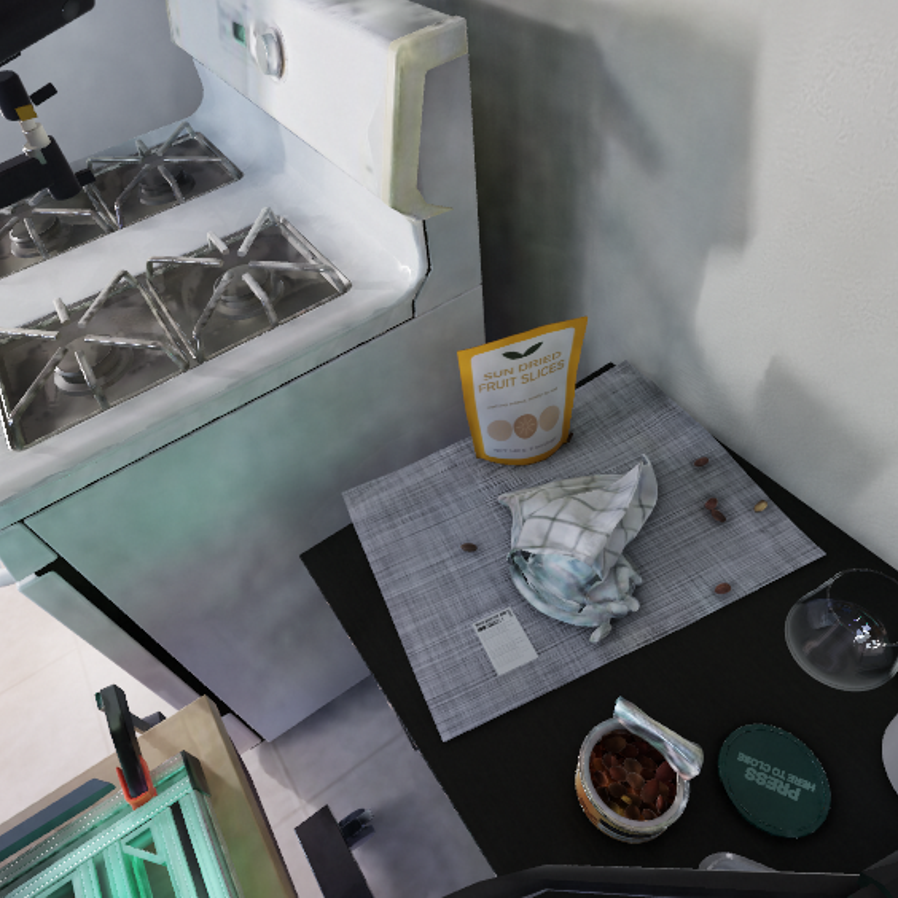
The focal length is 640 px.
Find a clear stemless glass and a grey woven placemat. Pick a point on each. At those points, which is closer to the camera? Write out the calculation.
Clear stemless glass: at (865, 653), depth: about 52.5 cm
Grey woven placemat: at (416, 561), depth: about 73.8 cm
Comparison: 52.5 < 73.8
Closer to the camera: clear stemless glass
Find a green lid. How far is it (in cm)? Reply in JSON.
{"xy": [785, 774], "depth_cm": 55.2}
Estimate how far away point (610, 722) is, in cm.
54.8
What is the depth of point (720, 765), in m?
0.563
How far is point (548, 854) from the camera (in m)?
0.545
